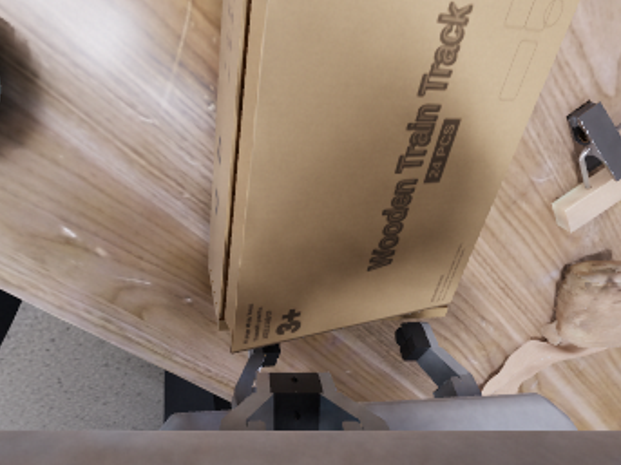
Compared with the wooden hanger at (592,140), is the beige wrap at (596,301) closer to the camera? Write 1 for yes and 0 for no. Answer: 0
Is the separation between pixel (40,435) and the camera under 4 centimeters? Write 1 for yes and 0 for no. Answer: 0
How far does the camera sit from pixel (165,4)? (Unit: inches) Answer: 7.2 inches
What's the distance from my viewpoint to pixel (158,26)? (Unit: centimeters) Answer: 18.5 centimeters
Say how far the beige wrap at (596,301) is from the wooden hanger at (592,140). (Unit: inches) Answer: 5.7 inches
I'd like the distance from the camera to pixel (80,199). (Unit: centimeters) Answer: 21.4 centimeters
